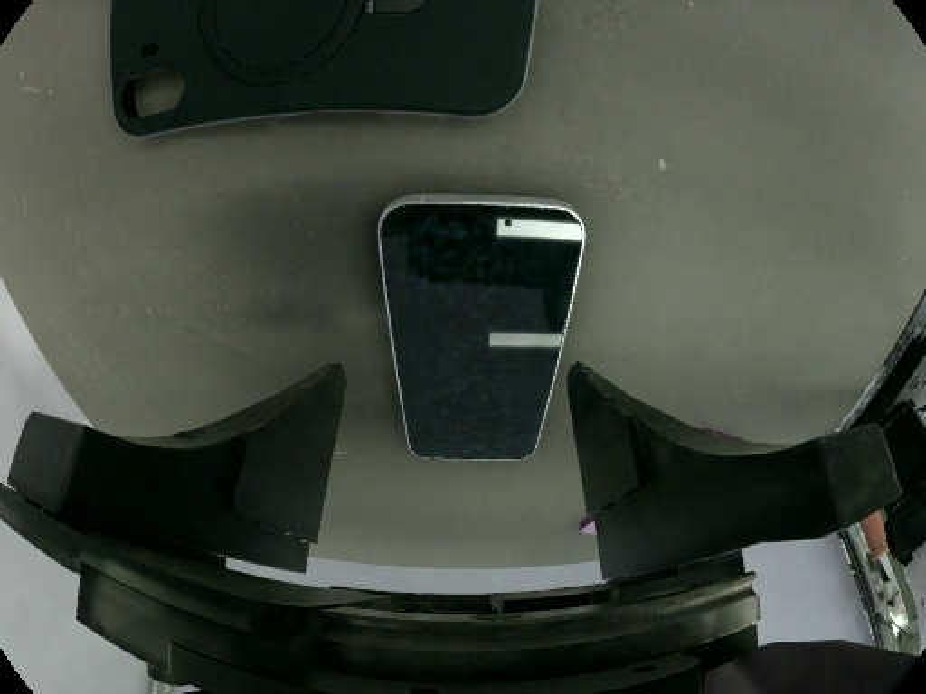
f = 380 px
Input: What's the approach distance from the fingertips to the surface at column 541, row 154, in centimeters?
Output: Something like 4.2 cm.
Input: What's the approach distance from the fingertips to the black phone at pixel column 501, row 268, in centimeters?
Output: Something like 2.0 cm.
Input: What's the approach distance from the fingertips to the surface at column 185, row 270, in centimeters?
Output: Something like 3.2 cm.
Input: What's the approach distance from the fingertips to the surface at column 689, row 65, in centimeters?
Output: Something like 5.2 cm.
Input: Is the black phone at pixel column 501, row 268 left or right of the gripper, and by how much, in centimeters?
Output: It comes to 1.7 cm to the right.
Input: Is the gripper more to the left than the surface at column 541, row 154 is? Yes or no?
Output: Yes.
